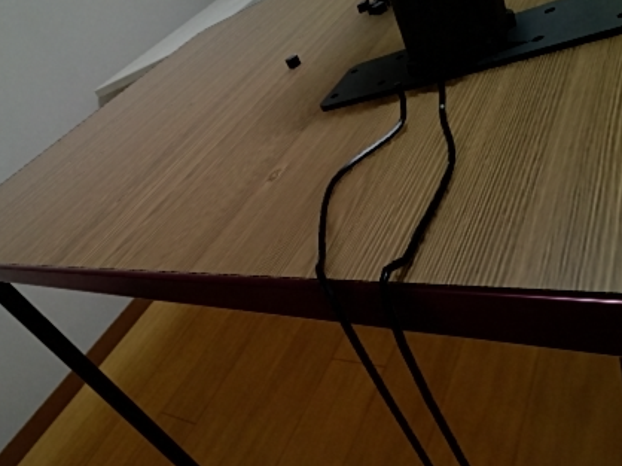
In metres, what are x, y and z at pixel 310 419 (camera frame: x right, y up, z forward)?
(-0.004, -0.428, 1.097)

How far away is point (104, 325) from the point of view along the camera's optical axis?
5.512 ft

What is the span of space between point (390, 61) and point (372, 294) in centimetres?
24.9

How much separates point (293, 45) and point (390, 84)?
0.989 feet

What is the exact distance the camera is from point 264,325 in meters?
1.44

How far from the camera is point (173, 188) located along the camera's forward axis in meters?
0.40

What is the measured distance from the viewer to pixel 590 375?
0.93 meters

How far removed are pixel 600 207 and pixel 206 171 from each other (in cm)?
28.8

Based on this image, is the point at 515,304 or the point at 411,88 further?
the point at 411,88

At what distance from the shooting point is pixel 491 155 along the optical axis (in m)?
0.23

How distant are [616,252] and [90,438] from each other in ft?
5.06

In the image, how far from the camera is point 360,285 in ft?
0.66

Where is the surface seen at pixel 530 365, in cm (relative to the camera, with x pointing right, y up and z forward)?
(42.6, -26.2, 98.9)

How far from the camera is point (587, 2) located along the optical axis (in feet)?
1.02

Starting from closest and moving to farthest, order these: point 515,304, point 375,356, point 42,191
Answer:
point 515,304
point 42,191
point 375,356

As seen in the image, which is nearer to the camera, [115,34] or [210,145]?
[210,145]

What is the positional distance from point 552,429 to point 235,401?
0.72 metres

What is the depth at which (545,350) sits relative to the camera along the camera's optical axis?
3.289ft

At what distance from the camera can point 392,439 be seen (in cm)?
97.7

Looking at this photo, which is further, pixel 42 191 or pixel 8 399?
pixel 8 399

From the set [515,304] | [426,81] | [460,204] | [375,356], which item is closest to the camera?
[515,304]

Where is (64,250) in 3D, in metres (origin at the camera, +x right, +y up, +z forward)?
(-0.216, -0.016, 0.404)

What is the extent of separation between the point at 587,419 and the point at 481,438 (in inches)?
6.86
